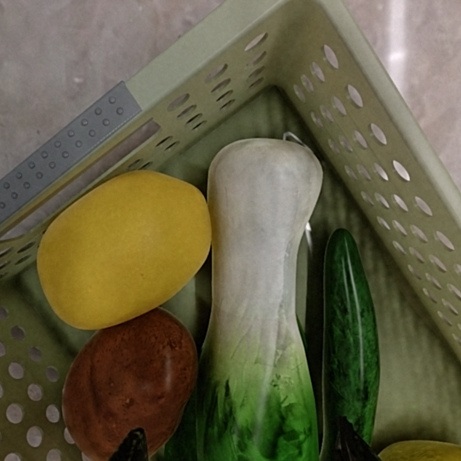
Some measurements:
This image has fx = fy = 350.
Question: Please work out how wide the yellow lemon located at <122, 269> is. Round it.
Answer: Approx. 3 inches

Question: Tell me the distance from the viewpoint to the yellow lemon located at <122, 269>. Round it.
Answer: Approx. 5 inches

